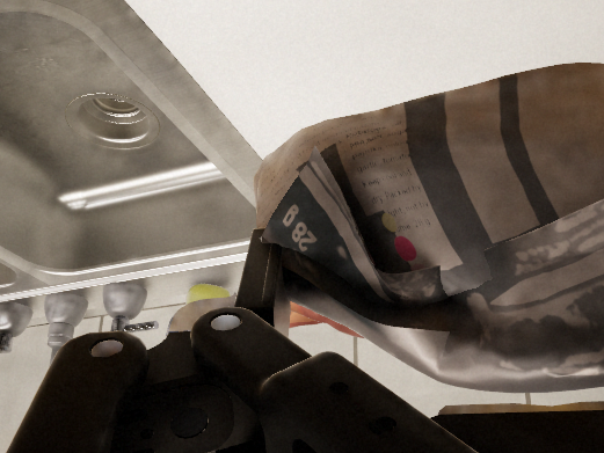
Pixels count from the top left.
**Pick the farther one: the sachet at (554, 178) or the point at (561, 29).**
It's the point at (561, 29).

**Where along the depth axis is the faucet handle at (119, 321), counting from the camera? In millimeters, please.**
About 952mm.

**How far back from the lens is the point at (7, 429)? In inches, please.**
The camera is 41.8in from the point at (7, 429).

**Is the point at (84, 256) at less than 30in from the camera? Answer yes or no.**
no

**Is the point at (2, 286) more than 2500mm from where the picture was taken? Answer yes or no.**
no

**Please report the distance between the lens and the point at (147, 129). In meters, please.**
About 0.892m.

